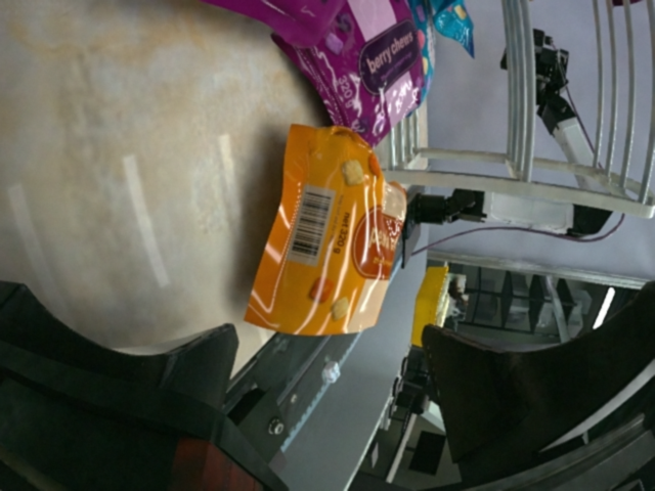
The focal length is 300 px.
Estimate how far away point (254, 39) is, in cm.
14.9
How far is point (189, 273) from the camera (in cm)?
13.9
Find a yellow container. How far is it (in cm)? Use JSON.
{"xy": [432, 277], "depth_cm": 92.6}
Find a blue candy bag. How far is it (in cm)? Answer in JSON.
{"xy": [457, 15], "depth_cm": 27.5}
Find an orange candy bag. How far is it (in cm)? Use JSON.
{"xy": [347, 232], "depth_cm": 17.6}
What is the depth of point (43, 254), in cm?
7.1
